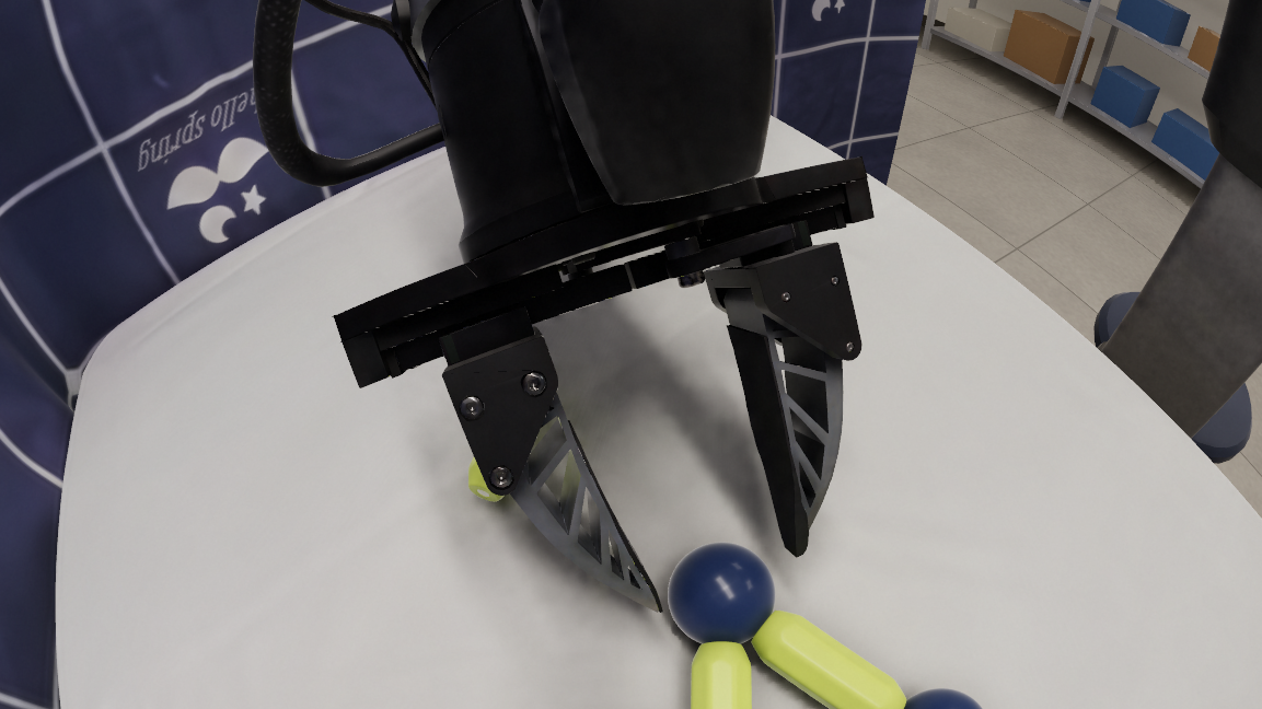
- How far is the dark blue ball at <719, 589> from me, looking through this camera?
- 0.160 m
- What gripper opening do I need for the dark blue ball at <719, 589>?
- 0.033 m
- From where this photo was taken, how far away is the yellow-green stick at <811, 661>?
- 0.153 m
